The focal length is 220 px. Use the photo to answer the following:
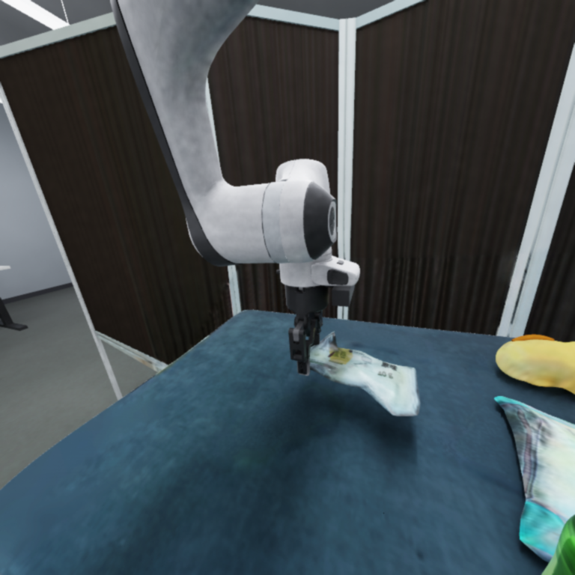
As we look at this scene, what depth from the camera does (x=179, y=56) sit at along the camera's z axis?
160 mm

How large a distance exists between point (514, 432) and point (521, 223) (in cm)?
79.5

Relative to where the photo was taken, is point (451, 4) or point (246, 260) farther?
point (451, 4)

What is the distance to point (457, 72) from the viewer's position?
2.434 feet

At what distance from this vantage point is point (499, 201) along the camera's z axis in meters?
0.794

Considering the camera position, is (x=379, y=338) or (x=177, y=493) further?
(x=379, y=338)

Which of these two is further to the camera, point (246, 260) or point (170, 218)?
point (170, 218)

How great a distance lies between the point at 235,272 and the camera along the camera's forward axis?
37.86 inches

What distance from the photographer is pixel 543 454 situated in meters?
0.294

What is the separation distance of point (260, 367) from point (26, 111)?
138.9 centimetres

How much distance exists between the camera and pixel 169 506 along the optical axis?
0.961 feet

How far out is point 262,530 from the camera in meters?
0.265

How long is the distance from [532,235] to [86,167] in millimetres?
1735

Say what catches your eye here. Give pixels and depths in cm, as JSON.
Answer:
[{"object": "white snack bag", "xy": [381, 376], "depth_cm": 36.3}, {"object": "yellow plush toy", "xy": [543, 356], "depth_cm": 40.9}]

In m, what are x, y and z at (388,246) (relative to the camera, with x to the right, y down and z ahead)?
(0.459, -0.185, 1.000)

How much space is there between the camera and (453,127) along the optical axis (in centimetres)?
78.7

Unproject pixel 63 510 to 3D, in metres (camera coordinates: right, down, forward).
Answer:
(-0.300, 0.299, 0.296)

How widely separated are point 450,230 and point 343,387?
0.803m
